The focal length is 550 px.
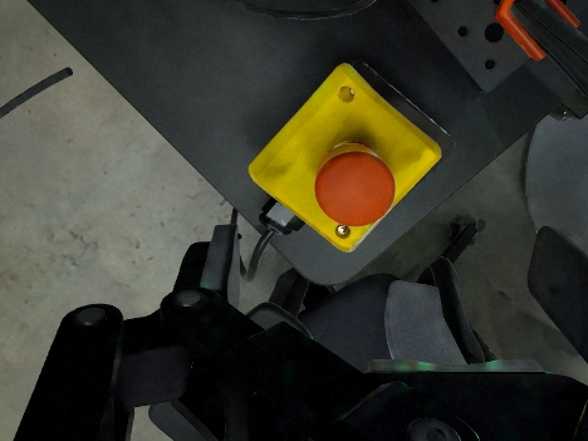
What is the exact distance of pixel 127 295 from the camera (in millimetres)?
1255

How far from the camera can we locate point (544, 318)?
1281 mm

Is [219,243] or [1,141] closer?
[219,243]

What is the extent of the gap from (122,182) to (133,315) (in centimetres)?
31.6

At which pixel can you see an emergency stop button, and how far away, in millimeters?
(361, 175), 247 millimeters

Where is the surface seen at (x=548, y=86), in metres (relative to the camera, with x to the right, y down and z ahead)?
(0.155, -0.082, 0.335)

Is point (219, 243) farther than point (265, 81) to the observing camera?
No

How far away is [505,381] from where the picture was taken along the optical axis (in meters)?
0.095

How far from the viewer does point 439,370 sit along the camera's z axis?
96 mm

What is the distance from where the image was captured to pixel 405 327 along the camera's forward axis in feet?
2.266

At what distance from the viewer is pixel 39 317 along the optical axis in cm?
126.7

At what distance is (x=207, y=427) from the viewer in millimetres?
106

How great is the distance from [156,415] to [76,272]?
0.646 meters

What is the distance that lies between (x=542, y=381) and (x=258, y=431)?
0.050m

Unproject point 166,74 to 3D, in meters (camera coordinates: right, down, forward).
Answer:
(-0.078, -0.089, 0.331)

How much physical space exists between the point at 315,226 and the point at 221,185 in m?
0.080

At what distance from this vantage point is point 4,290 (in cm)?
124.8

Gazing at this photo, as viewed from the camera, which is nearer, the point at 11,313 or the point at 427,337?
the point at 427,337
